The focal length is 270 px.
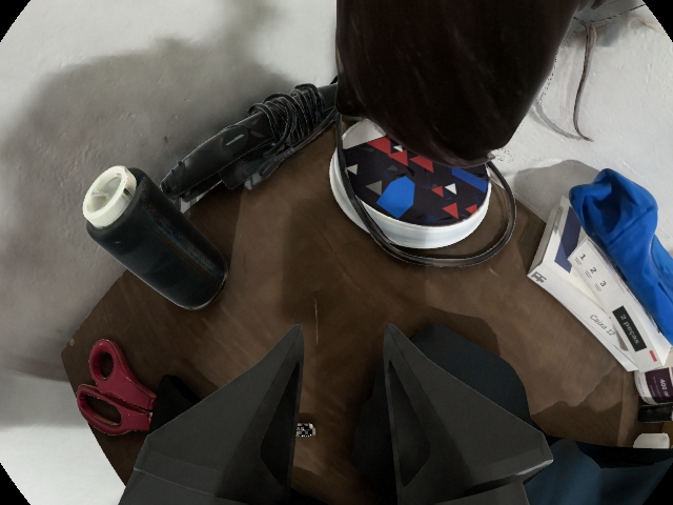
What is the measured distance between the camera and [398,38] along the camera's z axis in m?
0.110

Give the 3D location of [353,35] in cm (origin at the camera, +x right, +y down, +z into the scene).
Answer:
(1.1, -13.9, 13.6)

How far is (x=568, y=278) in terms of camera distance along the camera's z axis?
161 mm

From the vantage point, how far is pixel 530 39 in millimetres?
72

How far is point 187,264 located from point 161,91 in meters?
0.146

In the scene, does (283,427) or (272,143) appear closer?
(283,427)

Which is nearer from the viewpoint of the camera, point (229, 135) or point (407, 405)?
point (407, 405)

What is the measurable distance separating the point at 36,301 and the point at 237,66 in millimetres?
301

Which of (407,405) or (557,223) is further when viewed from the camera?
(557,223)

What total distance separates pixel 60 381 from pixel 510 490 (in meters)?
0.454

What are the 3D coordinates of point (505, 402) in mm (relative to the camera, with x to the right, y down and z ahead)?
(101, 90, 124)

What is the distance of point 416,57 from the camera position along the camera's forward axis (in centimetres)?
11.1

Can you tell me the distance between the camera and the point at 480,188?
8.10 inches

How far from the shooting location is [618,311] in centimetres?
12.7

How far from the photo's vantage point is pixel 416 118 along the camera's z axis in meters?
0.153

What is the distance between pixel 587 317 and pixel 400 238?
7.26 inches

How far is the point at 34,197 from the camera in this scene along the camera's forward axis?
0.113 metres
